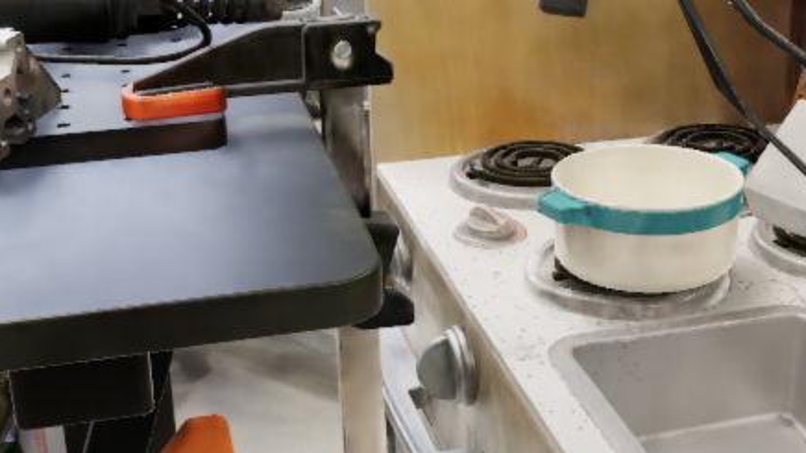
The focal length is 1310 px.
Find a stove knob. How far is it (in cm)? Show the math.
Pixel: (488, 217)
Endpoints: (465, 220), (512, 220)
Size in the image = 512 − 465 = 47 px
True size ≈ 3.4 cm
Depth = focal length × true size ÷ size in the image = 1310 × 3.4 ÷ 47 = 94.8 cm
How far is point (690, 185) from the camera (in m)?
0.898
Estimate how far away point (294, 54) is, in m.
0.536
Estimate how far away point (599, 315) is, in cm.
82.5
